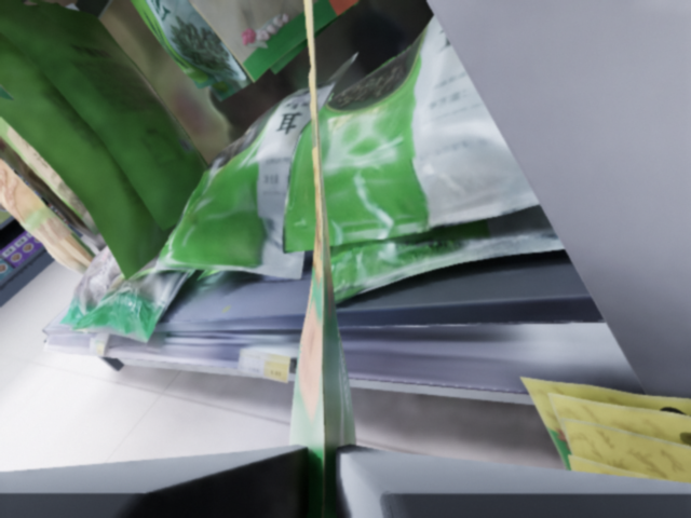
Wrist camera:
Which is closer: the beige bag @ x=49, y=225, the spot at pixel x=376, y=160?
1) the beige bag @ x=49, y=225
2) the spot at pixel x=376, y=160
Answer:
2) the spot at pixel x=376, y=160
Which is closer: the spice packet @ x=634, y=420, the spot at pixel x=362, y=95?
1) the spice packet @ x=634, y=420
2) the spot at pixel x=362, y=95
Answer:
1) the spice packet @ x=634, y=420
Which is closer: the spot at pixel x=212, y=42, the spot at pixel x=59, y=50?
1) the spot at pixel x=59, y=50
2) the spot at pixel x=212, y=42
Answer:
2) the spot at pixel x=212, y=42
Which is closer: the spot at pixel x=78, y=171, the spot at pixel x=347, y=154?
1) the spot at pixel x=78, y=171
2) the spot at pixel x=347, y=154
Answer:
2) the spot at pixel x=347, y=154
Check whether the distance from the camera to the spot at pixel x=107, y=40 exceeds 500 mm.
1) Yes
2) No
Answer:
1) Yes
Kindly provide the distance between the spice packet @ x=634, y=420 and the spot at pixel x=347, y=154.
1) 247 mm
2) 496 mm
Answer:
1) 247 mm
